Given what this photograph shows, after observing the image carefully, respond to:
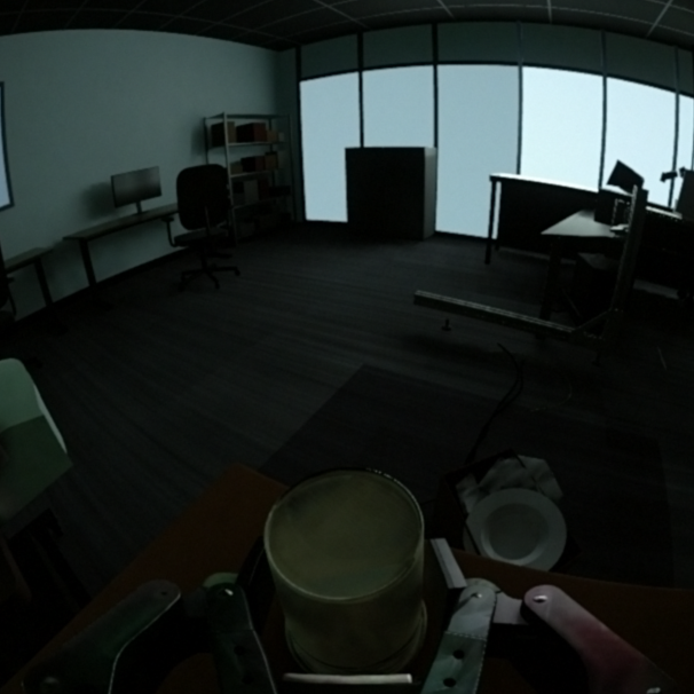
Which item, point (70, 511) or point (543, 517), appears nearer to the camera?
point (543, 517)

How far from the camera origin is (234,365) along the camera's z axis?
1.997 metres

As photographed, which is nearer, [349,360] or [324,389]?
[324,389]

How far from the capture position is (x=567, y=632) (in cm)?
5.9

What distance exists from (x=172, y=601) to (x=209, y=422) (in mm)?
1638

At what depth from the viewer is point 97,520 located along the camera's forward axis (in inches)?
41.50

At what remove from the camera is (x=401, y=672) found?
0.122 metres

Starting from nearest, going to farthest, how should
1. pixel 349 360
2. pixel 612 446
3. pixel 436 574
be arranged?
pixel 436 574 < pixel 612 446 < pixel 349 360

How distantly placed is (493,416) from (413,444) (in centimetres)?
40.3

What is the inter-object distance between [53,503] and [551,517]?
5.929ft

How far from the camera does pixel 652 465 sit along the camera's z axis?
1.129 m

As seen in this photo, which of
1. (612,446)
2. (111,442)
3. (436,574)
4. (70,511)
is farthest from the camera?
(111,442)

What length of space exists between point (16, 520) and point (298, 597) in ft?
5.787

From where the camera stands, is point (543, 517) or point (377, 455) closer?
point (543, 517)

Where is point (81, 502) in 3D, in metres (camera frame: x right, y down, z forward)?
(-1.081, 0.632, 1.115)

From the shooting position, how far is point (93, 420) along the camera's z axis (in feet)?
5.112

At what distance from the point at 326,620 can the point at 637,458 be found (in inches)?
67.85

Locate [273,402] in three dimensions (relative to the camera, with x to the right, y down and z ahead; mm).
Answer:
(-353, 265, 1702)

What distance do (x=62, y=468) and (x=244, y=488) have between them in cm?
27.4

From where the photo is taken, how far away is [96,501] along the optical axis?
113.3cm

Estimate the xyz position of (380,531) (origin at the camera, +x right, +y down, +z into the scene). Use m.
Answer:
(0.011, 0.060, 0.108)

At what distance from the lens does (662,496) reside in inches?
38.69

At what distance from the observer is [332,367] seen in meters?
1.957
